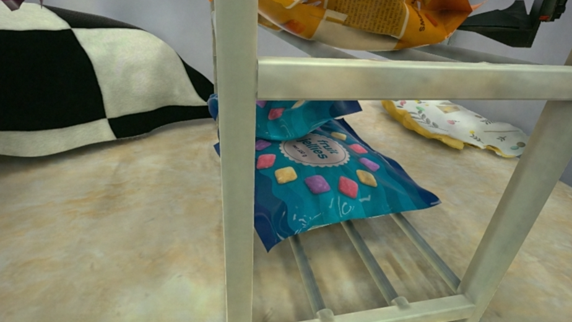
real distance the point at column 151, row 192 to the point at column 192, row 33 - 0.473 metres.
straight-line distance the point at column 278, row 141 to the point at column 45, row 33 - 0.369 metres.
the point at column 278, row 141 distance from lens - 0.352 metres.
the point at column 192, row 33 depth value - 0.699 metres.
camera range to the point at column 439, row 301 - 0.214 metres.
camera range to the point at column 291, row 36 - 0.238 metres.
measured depth of the point at column 527, row 133 - 0.593 metres.
